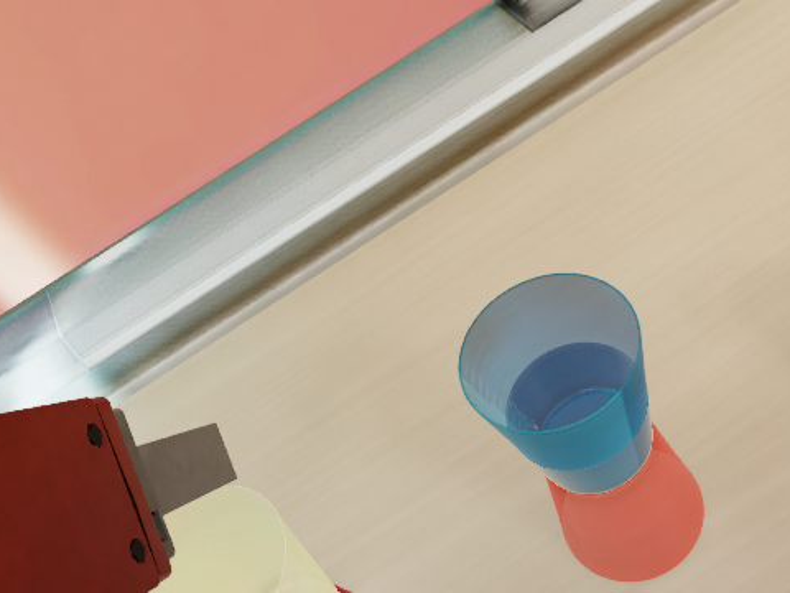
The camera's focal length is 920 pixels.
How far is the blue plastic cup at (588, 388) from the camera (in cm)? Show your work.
Real span ≈ 9.7 cm
Edge pixels: (492, 300), (651, 447)
Span in the image = √((651 − 492)² + (447 − 300)²) = 217 px
Depth = focal length × real span / span in the image = 920 × 9.7 / 217 = 41.1 cm
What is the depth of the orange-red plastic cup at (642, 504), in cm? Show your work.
Real span ≈ 7.3 cm
Edge pixels: (567, 543), (694, 479)
Span in the image = √((694 − 567)² + (543 − 479)²) = 142 px
Depth = focal length × real span / span in the image = 920 × 7.3 / 142 = 47.3 cm
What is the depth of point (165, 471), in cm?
26.6
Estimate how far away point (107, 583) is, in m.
0.178
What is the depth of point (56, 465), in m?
0.177
